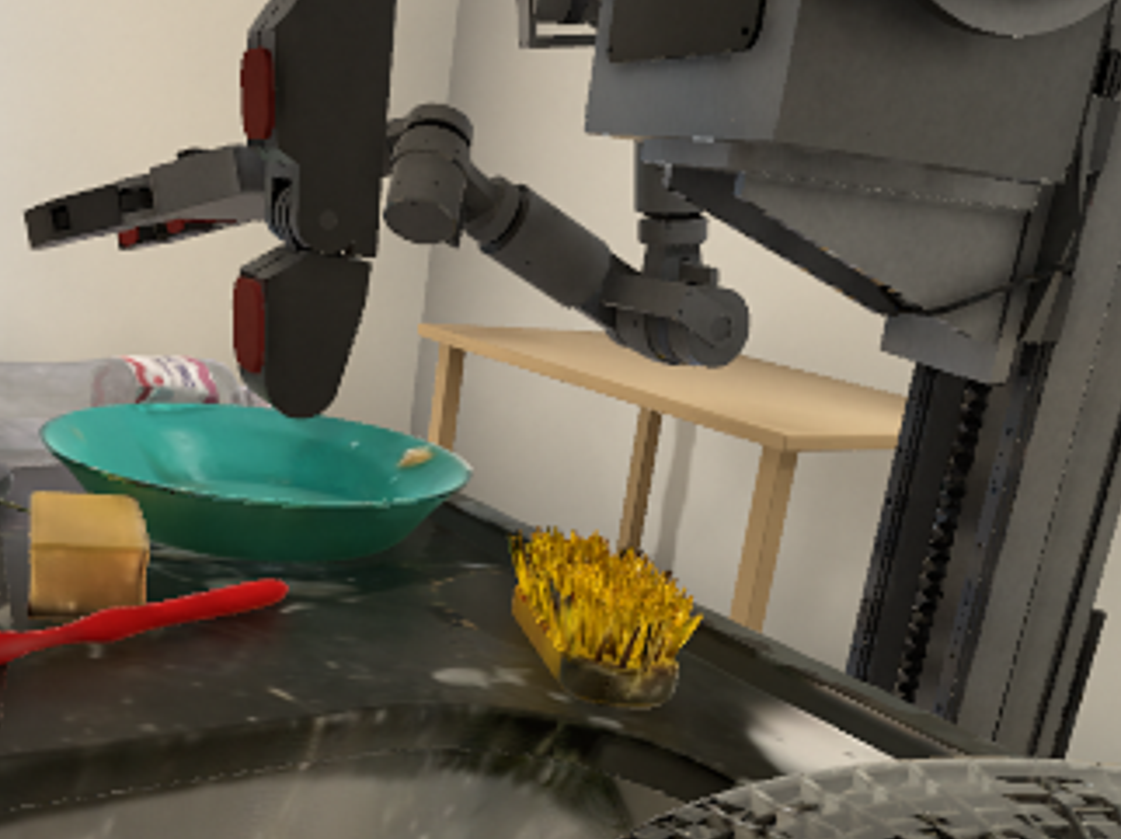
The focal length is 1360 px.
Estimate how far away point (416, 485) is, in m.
0.752
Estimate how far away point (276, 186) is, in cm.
45.9
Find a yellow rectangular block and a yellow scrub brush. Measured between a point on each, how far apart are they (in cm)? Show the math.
Yellow rectangular block: pixel (102, 541), depth: about 55.0 cm
Yellow scrub brush: pixel (614, 624), depth: about 53.0 cm
Difference in the image plane: about 20.7 cm
Depth difference = 55.0 - 53.0 = 2.0 cm
Straight-line distance = sqrt(difference in the image plane^2 + depth difference^2) = sqrt(20.7^2 + 2.0^2) = 20.8 cm
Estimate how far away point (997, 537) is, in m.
0.927
